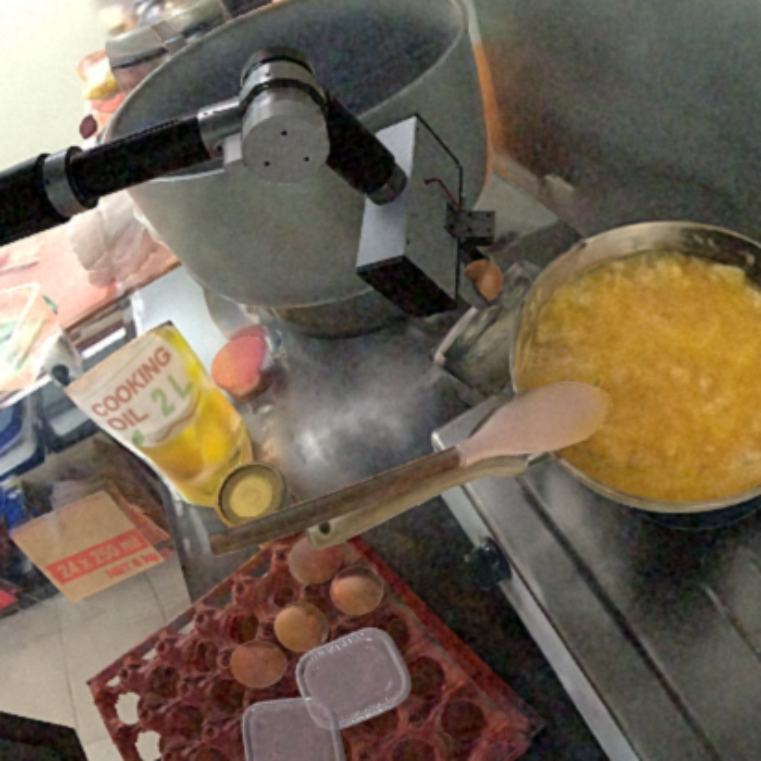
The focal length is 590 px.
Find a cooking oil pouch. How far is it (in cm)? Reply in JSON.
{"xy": [163, 411], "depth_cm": 61.7}
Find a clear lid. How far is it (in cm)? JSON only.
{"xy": [278, 732], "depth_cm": 37.5}
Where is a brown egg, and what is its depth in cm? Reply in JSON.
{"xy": [354, 598], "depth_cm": 42.2}
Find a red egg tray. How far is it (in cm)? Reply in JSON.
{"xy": [167, 641], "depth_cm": 46.3}
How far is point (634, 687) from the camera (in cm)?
33.6
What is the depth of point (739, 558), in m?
0.365
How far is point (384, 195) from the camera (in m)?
0.449
